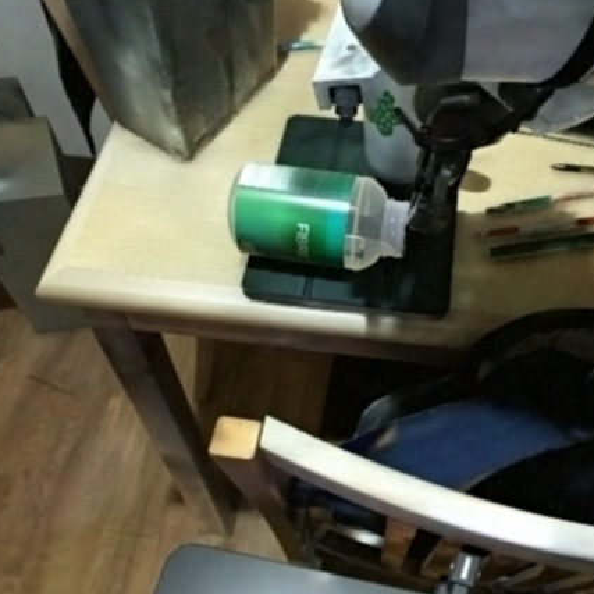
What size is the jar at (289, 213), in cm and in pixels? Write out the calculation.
Physical size ~ 15.3 cm
Opposite edges: (228, 205), (404, 229)
Size in pixels = sqrt((404 - 228)**2 + (229 - 205)**2) = 178 px
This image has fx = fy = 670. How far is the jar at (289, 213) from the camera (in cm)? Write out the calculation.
Depth = focal length * physical size / size in pixels = 670 * 15.3 / 178 = 57.6 cm
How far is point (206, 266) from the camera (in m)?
0.65
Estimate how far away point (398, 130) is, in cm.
62.1
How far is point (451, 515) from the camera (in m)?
0.42
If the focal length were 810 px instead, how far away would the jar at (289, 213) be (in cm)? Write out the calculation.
Depth = focal length * physical size / size in pixels = 810 * 15.3 / 178 = 69.6 cm
